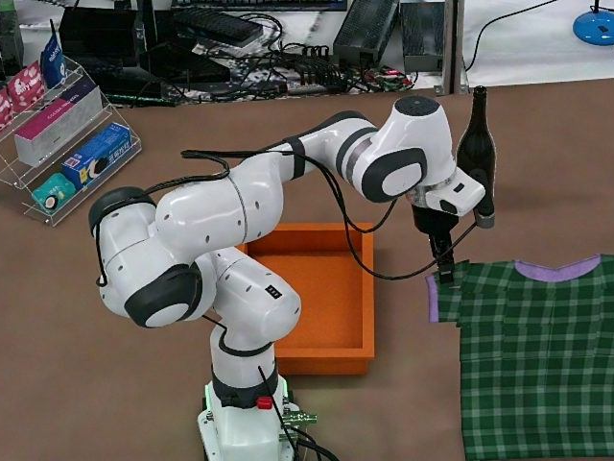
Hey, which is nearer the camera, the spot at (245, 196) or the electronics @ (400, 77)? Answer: the spot at (245, 196)
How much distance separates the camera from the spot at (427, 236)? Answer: 2.99 meters
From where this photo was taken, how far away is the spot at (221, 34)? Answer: 3.54 meters
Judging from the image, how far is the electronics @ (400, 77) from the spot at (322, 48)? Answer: 0.24 meters
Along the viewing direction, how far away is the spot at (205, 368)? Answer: 2.73 meters
